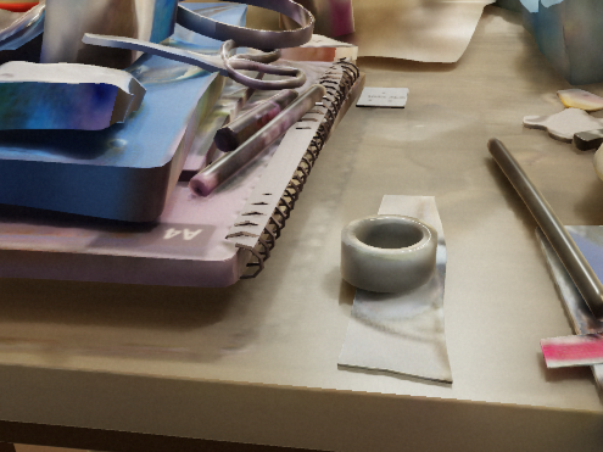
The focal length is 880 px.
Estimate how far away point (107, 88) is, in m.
0.317
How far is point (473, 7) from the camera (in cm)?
63.3
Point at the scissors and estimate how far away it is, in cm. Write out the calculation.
Location: (174, 54)
Edge pixels: (84, 34), (305, 76)
Apparent size = sqrt((305 - 84)**2 + (76 - 34)**2) = 225 px
Actual size ~ 10.2 cm
Depth = focal length * actual size / apparent size = 880 * 10.2 / 225 = 39.9 cm
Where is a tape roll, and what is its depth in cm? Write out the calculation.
Location: (398, 257)
Edge pixels: (341, 253), (435, 253)
Apparent size = 435 - 341 = 94 px
Actual size ~ 3.4 cm
Depth = focal length * actual size / apparent size = 880 * 3.4 / 94 = 31.8 cm
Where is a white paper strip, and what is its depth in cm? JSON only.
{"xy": [405, 347], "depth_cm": 28.7}
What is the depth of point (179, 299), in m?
0.320
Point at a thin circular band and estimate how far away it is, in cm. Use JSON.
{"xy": [184, 20], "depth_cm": 42.6}
